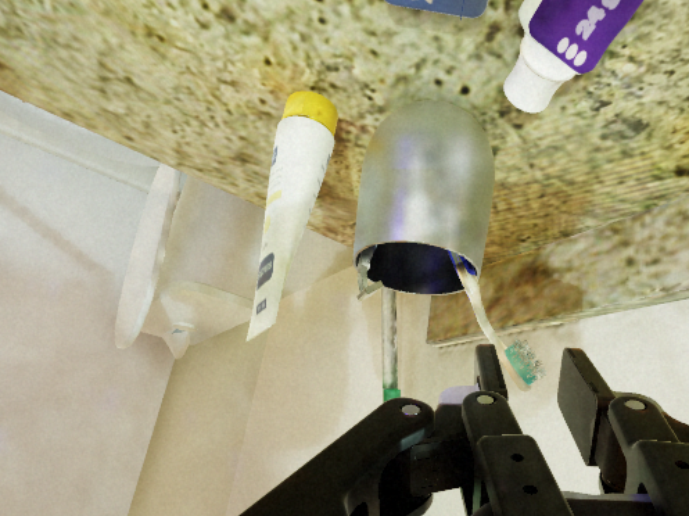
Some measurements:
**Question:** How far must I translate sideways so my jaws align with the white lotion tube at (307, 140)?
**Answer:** 4.5 inches left

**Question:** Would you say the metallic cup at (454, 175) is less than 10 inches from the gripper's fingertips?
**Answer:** yes

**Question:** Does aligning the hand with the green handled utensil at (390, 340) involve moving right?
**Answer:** no

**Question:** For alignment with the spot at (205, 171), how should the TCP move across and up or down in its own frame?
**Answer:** 9.3 inches left, then 2.2 inches up

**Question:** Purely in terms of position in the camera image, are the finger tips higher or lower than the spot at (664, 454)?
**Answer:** higher

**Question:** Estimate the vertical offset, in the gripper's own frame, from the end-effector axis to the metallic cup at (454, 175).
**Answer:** 2.4 inches up

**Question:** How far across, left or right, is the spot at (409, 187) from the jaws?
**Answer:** 1.9 inches left

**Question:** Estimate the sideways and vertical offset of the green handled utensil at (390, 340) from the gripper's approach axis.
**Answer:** 3.3 inches left, then 5.2 inches down

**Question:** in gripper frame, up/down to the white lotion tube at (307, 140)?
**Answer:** 3.1 inches up

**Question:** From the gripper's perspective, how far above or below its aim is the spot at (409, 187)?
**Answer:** 2.1 inches up

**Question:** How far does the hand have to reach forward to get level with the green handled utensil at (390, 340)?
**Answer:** ~13.7 inches

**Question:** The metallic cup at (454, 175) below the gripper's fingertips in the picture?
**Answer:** no

